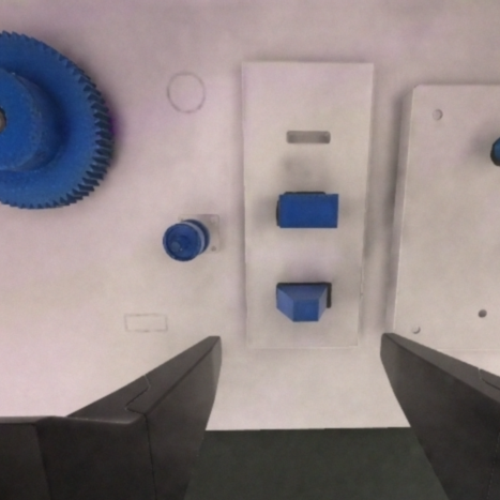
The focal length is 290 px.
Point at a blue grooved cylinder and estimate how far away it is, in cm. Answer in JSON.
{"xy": [181, 237], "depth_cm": 10.2}
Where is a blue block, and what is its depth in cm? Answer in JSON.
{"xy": [309, 311], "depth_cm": 11.0}
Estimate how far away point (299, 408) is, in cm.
14.7
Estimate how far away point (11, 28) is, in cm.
11.1
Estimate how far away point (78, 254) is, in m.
0.129
